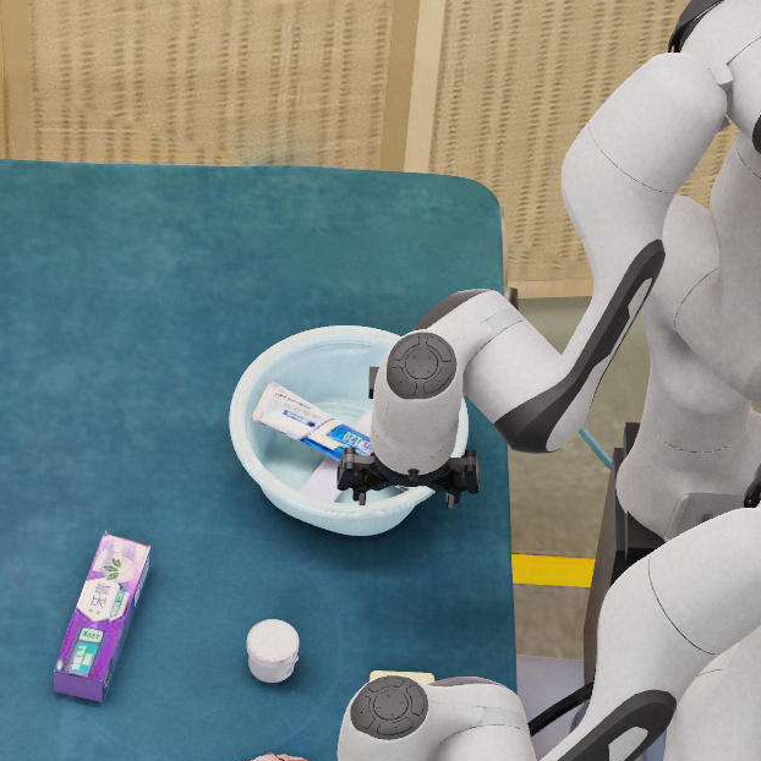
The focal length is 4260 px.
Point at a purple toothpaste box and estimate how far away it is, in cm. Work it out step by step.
Pixel: (126, 582)
Endpoints: (75, 609), (128, 627)
Size in the image = sqrt((128 - 75)^2 + (627 - 609)^2) = 56 px
Real size ≈ 5.9 cm
Distance from the camera = focal length * real size / size in the image = 4260 * 5.9 / 56 = 448.8 cm
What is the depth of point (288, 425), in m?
4.639
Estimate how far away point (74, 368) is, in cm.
476.9
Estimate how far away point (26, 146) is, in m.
5.420
